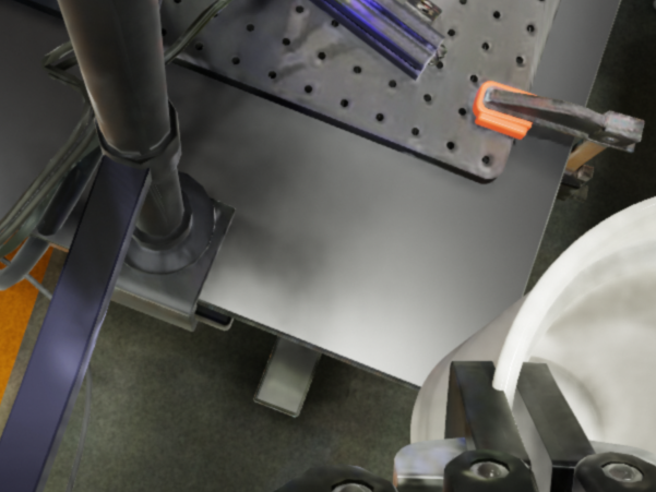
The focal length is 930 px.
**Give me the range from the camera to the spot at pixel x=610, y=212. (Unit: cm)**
Estimated at 156.4 cm.

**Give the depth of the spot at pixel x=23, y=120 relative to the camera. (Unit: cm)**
59.6 cm, roughly.

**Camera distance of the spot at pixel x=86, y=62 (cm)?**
It's roughly 30.8 cm from the lens.

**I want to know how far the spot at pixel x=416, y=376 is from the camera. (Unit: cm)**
About 59.3 cm from the camera.

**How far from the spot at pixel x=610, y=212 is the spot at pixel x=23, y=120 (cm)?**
Around 117.6 cm, point to point.

